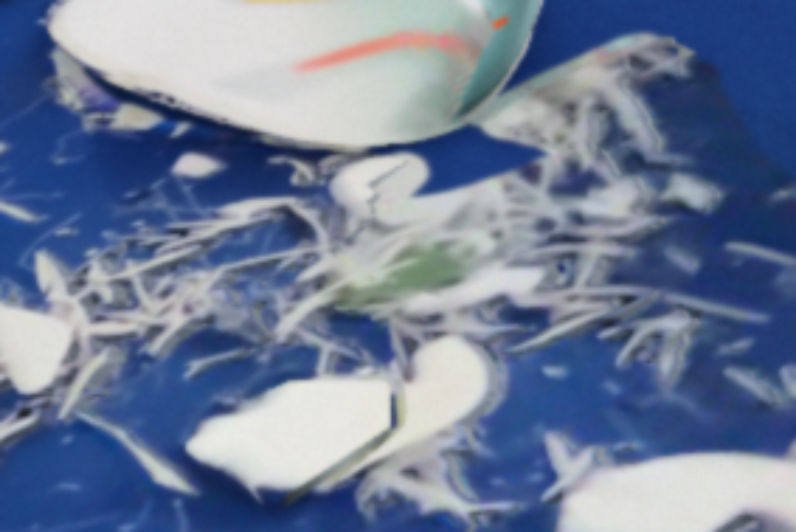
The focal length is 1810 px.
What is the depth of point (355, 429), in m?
0.907
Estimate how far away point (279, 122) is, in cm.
106.3
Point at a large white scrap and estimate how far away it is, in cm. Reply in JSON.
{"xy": [265, 451], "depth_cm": 89.3}
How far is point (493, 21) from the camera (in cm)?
106.5
